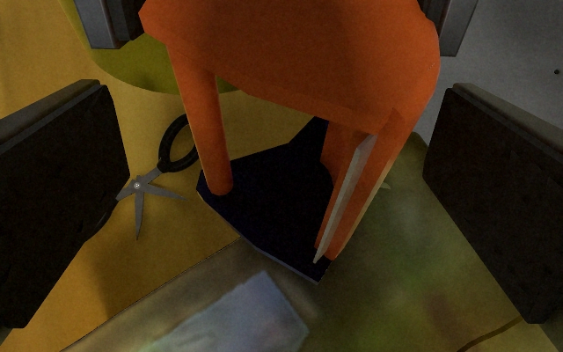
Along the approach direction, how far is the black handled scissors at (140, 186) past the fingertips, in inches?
6.1 inches
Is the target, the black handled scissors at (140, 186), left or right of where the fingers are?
left
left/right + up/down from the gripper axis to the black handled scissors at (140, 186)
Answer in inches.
4.4 inches to the left, then 4.5 inches down
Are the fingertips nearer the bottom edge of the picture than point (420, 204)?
no
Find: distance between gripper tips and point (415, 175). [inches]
2.0 inches
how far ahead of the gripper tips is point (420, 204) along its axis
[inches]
0.4 inches
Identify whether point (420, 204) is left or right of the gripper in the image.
right
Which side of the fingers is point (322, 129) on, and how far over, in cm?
1.4 centimeters to the right
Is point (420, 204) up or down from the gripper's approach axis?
down
